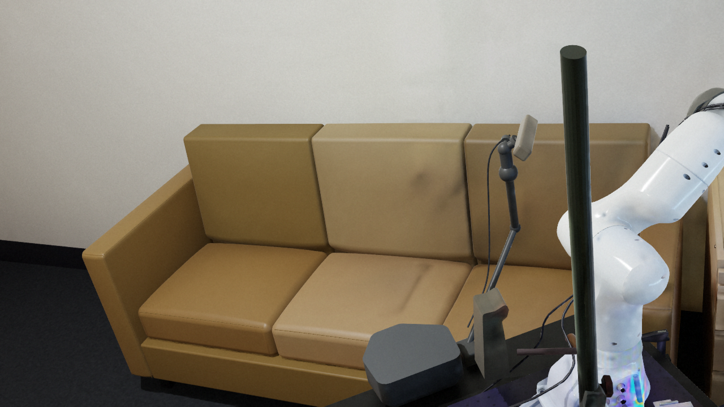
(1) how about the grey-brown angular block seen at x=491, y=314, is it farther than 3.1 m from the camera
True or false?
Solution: false
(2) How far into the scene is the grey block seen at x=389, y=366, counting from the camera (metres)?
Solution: 1.7
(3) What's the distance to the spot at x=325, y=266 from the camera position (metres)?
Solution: 2.8
